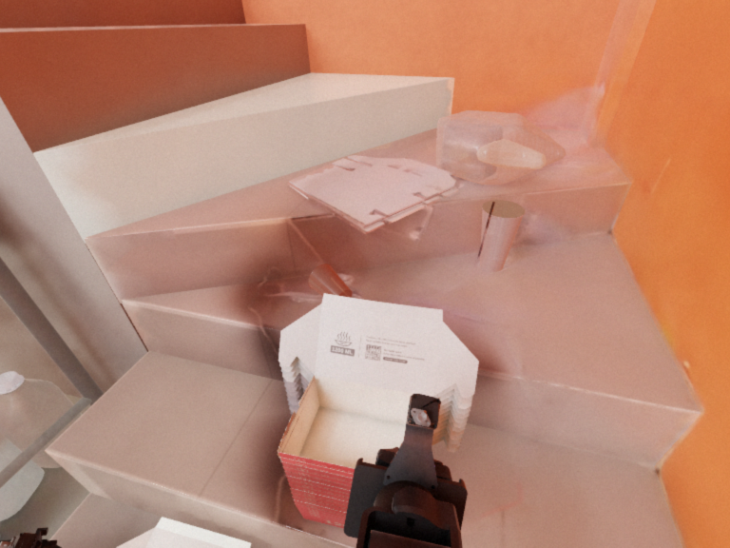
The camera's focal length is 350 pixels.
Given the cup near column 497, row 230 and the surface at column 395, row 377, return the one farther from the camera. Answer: cup near column 497, row 230
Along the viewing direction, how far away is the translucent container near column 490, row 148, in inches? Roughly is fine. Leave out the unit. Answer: 27
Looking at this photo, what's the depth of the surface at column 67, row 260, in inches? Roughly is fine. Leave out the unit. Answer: 30
